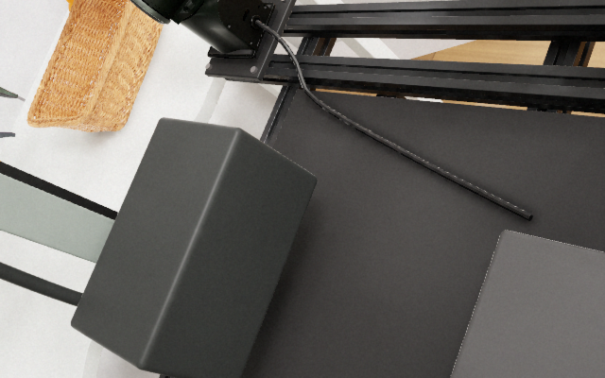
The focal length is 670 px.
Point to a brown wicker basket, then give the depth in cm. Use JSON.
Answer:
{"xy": [122, 87], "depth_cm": 109.2}

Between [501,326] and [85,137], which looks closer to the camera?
[501,326]

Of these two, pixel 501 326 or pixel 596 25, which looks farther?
pixel 596 25

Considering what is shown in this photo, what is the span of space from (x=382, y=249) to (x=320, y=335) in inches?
4.23

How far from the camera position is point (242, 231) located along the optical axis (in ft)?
1.962

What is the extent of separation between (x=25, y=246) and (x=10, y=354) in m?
0.194

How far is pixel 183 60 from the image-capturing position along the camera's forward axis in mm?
1079

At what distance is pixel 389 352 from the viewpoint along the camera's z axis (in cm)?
62.2

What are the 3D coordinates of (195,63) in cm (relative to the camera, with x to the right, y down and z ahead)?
(-16.9, -19.8, 105.4)

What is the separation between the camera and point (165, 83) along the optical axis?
3.562 ft

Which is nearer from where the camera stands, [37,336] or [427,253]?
[427,253]

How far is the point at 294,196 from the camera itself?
0.639m

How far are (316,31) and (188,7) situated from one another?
163 mm

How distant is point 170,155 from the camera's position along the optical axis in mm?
624

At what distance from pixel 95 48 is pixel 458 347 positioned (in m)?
0.888

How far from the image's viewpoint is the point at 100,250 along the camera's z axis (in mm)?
659

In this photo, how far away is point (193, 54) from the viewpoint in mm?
1068

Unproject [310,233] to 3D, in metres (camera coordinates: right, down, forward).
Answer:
(0.009, 0.050, 0.737)
